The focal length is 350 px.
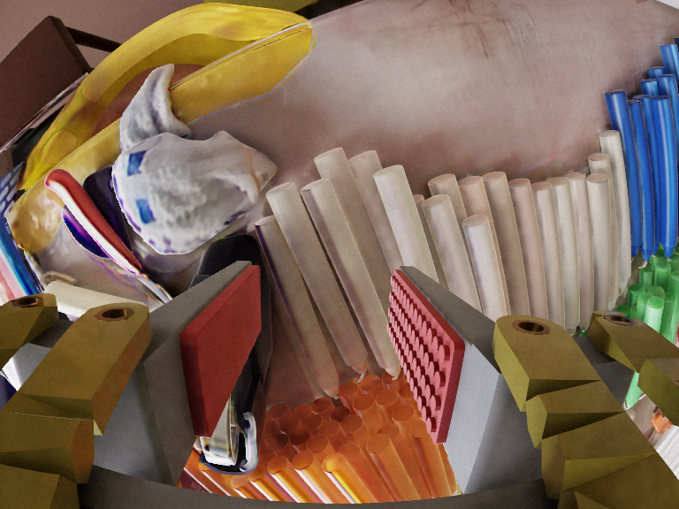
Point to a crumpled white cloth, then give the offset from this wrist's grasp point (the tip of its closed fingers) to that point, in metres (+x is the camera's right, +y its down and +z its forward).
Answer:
[148, 172], offset (-0.125, -0.070, 0.103)

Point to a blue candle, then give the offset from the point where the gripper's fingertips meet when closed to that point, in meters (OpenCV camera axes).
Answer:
[646, 204], offset (0.350, -0.071, 0.179)

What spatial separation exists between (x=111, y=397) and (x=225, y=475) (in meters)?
0.354

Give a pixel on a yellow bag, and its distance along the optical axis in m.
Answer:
(211, 38), 0.312 m

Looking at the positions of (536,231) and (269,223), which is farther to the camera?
(536,231)

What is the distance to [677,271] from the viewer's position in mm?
304

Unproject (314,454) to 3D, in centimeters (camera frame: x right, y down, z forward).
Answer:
(-2.3, 18.5, 28.9)

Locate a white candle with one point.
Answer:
(481, 256)

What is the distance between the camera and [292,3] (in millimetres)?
581

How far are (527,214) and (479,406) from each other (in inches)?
11.06

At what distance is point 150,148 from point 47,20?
0.318 metres

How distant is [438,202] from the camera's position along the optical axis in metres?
0.253

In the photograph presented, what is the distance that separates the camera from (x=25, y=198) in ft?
0.811

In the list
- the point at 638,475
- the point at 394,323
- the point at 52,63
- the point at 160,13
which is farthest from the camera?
the point at 160,13

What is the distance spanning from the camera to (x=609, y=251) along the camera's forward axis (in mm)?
294

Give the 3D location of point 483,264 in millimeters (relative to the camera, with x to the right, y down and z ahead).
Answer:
(118, 8, 272)

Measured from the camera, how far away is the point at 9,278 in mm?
246

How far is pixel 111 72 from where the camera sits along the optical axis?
0.991ft

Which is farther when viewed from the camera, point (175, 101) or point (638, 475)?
point (175, 101)

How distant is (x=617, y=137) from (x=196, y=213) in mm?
383

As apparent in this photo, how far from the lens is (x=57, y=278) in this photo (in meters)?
0.275
